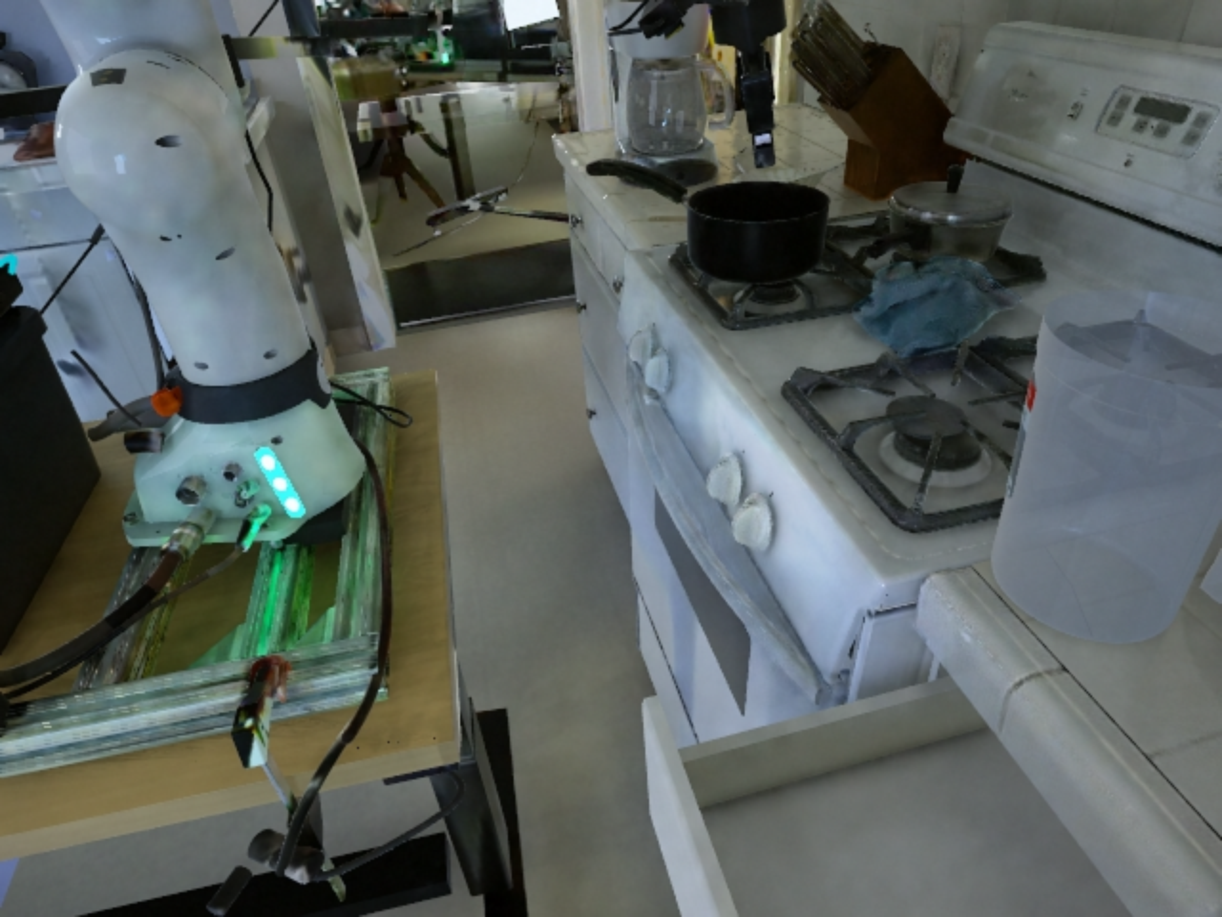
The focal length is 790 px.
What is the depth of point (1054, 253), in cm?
109.9
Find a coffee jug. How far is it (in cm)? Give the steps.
Pixel: (682, 106)
Endpoints: (628, 105), (735, 105)
Size in the image = 735 − 628 = 107 px
True size ≈ 19.3 cm
Depth = focal length × true size ÷ size in the image = 790 × 19.3 ÷ 107 = 142.5 cm
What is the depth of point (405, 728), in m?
0.605
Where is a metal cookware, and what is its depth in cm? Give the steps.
Pixel: (938, 209)
Endpoints: (892, 194), (1010, 194)
Size in the image = 1010 − 892 = 118 px
True size ≈ 14.9 cm
Depth = focal length × true size ÷ size in the image = 790 × 14.9 ÷ 118 = 99.8 cm
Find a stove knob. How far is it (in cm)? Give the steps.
Pixel: (726, 480)
Endpoints: (724, 454), (724, 503)
Size in the image = 503 − 454 = 49 px
True size ≈ 5.4 cm
Depth = focal length × true size ÷ size in the image = 790 × 5.4 ÷ 49 = 87.1 cm
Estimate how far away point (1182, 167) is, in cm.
86.2
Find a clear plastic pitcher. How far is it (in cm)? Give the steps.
Pixel: (1127, 539)
Endpoints: (1084, 637), (1158, 292)
Size in the image = √((1158 − 1084)² + (637 − 292)²) = 353 px
True size ≈ 23.3 cm
Depth = focal length × true size ÷ size in the image = 790 × 23.3 ÷ 353 = 52.1 cm
